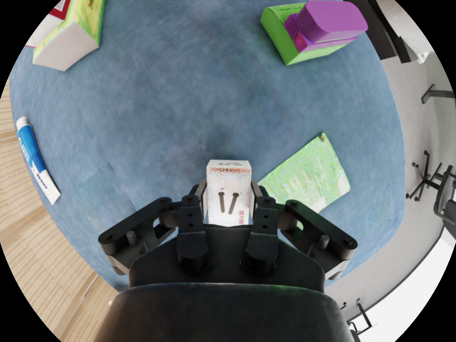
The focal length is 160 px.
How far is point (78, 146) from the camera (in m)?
0.171
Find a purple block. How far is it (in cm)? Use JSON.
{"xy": [340, 22], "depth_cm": 6.3}
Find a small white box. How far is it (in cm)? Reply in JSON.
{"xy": [224, 181], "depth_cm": 13.4}
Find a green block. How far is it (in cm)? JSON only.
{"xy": [288, 53], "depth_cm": 12.3}
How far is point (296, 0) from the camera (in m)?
0.113
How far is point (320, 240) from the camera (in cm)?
6.9
